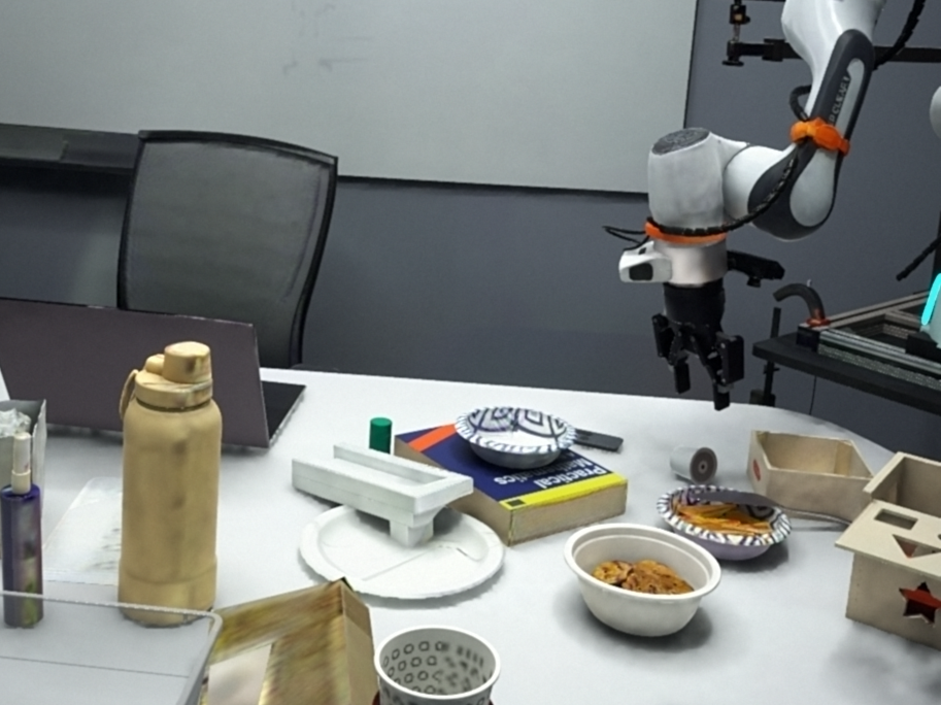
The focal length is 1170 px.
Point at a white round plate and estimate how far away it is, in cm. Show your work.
Location: (382, 561)
Edges: (299, 550), (505, 554)
Size in pixels = sqrt((505 - 299)^2 + (554 - 550)^2) = 206 px
Actual size ≈ 22.0 cm
Depth = focal length * actual size / size in pixels = 1170 * 22.0 / 206 = 125.0 cm
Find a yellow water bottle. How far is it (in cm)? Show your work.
Location: (183, 522)
Edges: (122, 475), (219, 476)
Size in pixels = sqrt((219 - 122)^2 + (476 - 475)^2) = 97 px
Actual size ≈ 9.0 cm
Depth = focal length * actual size / size in pixels = 1170 * 9.0 / 97 = 108.6 cm
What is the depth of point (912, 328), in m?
1.898
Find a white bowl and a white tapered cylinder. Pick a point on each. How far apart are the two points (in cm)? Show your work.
White bowl: at (632, 614), depth ≈ 112.5 cm
White tapered cylinder: at (702, 466), depth ≈ 150.9 cm
Difference in the image plane ≈ 17.1 cm
Depth difference = 150.9 - 112.5 = 38.4 cm
Distance = sqrt(difference in the image plane^2 + depth difference^2) = sqrt(17.1^2 + 38.4^2) = 42.0 cm
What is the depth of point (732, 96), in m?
2.791
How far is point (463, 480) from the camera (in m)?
1.327
